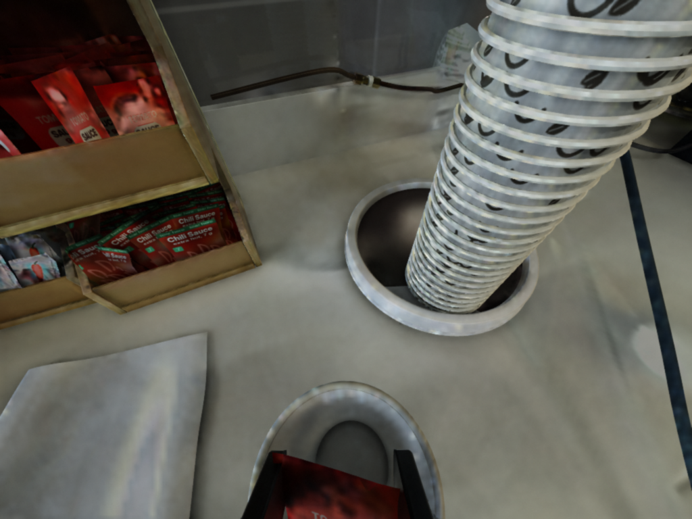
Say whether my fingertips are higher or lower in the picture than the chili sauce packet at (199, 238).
lower
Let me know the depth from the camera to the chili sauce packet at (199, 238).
274 mm
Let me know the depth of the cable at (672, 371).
162 mm
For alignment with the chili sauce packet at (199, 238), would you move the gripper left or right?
left
